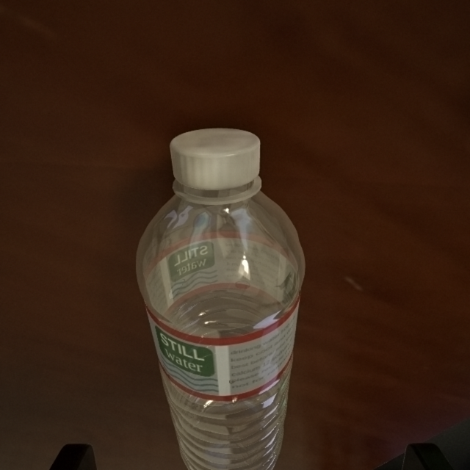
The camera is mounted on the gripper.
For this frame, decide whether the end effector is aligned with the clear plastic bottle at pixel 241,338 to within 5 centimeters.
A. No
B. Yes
B
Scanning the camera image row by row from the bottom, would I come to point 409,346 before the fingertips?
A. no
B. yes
A
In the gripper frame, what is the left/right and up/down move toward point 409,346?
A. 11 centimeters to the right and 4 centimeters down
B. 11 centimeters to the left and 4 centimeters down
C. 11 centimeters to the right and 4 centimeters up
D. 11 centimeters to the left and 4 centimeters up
A
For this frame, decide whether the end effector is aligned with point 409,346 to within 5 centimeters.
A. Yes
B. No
B
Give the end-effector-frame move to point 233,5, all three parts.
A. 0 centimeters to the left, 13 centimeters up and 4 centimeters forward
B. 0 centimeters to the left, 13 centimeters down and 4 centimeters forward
A
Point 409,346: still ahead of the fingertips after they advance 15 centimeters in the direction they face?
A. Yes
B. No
B
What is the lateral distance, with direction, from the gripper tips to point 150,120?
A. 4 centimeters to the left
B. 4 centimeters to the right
A
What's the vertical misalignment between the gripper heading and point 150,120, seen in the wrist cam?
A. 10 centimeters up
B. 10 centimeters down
A
